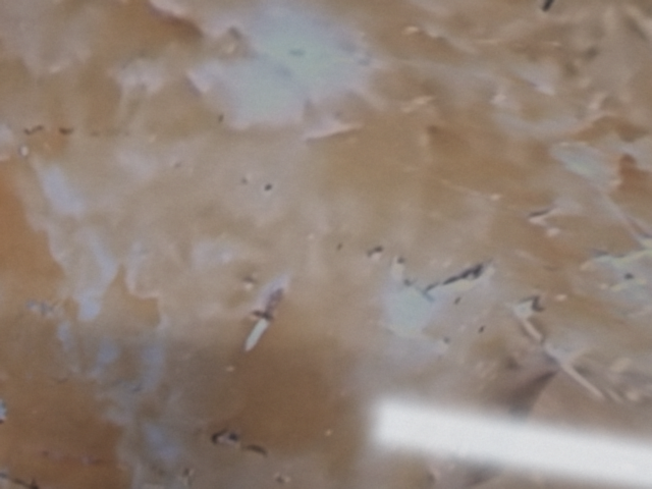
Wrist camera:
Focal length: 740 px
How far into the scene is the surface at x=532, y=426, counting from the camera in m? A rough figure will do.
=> Somewhere near 0.24 metres.
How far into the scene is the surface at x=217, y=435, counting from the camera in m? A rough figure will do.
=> Somewhere near 0.24 metres.
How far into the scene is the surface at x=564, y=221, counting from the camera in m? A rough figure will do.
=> Somewhere near 0.25 metres.
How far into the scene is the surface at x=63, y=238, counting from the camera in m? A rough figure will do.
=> Somewhere near 0.26 metres.
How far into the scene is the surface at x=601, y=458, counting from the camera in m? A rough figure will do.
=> Somewhere near 0.24 metres.
